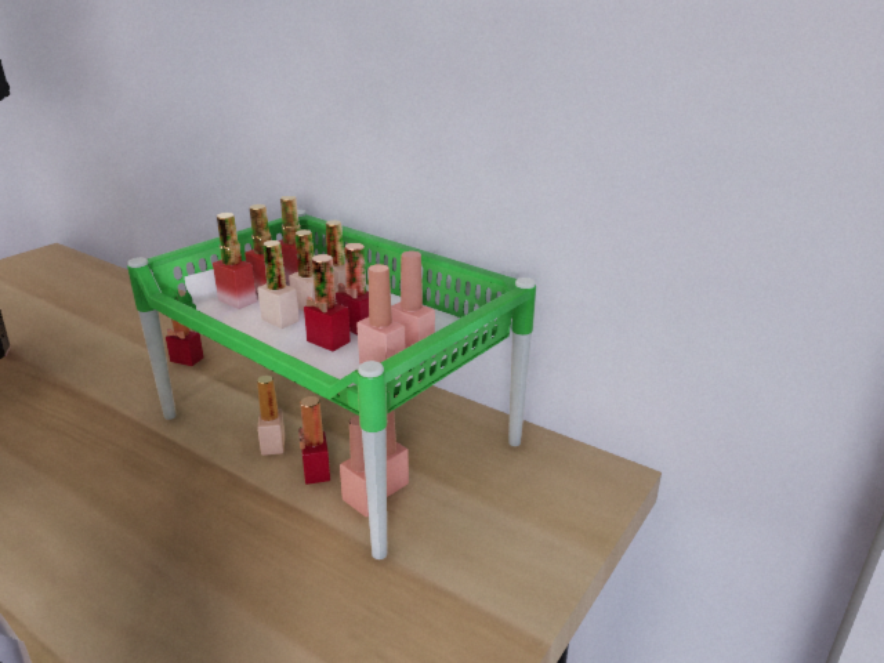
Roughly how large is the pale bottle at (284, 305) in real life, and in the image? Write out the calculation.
Real span ≈ 3.5 cm
Edge pixels: (259, 307), (298, 304)
Apparent span = √((298 - 259)² + (307 - 304)²) = 39 px
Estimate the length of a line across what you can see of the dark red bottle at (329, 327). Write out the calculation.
Real span ≈ 3.7 cm
Edge pixels: (305, 330), (349, 326)
Apparent span = √((349 - 305)² + (330 - 326)²) = 44 px
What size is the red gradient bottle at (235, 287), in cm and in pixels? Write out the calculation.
Real span ≈ 4.1 cm
Edge pixels: (232, 265), (238, 309)
Apparent span = √((238 - 232)² + (309 - 265)²) = 44 px
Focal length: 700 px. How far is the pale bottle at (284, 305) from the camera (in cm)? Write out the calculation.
Depth = focal length × real span / apparent span = 700 × 3.5 / 39 = 62.8 cm
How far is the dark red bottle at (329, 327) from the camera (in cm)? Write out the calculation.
Depth = focal length × real span / apparent span = 700 × 3.7 / 44 = 58.9 cm
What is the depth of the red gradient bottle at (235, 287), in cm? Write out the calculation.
Depth = focal length × real span / apparent span = 700 × 4.1 / 44 = 65.2 cm
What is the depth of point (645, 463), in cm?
63.1
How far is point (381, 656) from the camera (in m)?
0.455
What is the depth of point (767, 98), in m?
0.464
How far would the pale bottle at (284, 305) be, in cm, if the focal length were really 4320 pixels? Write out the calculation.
Depth = focal length × real span / apparent span = 4320 × 3.5 / 39 = 387.7 cm
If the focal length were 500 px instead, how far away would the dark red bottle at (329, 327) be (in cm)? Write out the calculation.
Depth = focal length × real span / apparent span = 500 × 3.7 / 44 = 42.0 cm
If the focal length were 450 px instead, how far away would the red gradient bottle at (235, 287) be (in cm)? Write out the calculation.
Depth = focal length × real span / apparent span = 450 × 4.1 / 44 = 41.9 cm
